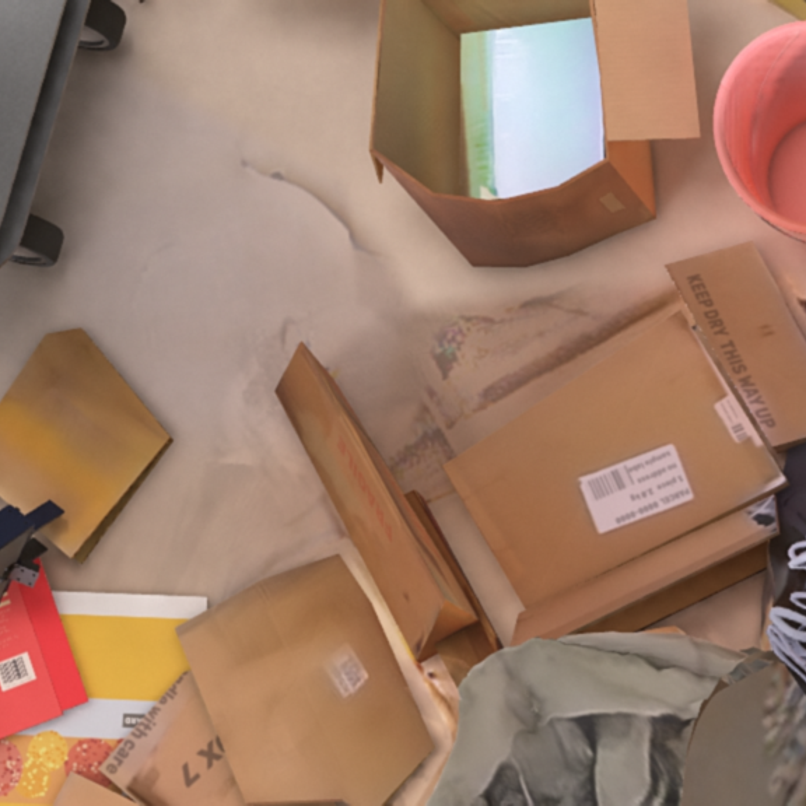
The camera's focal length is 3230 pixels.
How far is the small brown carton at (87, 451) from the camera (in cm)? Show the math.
Physical size ≈ 22.5 cm
Edge pixels: (7, 392), (138, 489)
Apparent size = √((138 − 7)² + (489 − 392)²) = 163 px
Depth = focal length × physical size ÷ apparent size = 3230 × 22.5 ÷ 163 = 445.9 cm
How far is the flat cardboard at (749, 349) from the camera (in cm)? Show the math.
Physical size ≈ 11.2 cm
Edge pixels: (722, 365), (797, 323)
Apparent size = √((797 − 722)² + (365 − 323)²) = 86 px
Depth = focal length × physical size ÷ apparent size = 3230 × 11.2 ÷ 86 = 420.7 cm
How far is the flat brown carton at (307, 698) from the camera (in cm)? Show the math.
Physical size ≈ 25.2 cm
Edge pixels: (219, 738), (397, 659)
Apparent size = √((397 − 219)² + (738 − 659)²) = 195 px
Depth = focal length × physical size ÷ apparent size = 3230 × 25.2 ÷ 195 = 417.4 cm
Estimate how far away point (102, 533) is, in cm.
431.4
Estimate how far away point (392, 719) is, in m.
4.18
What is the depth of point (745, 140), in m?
4.11
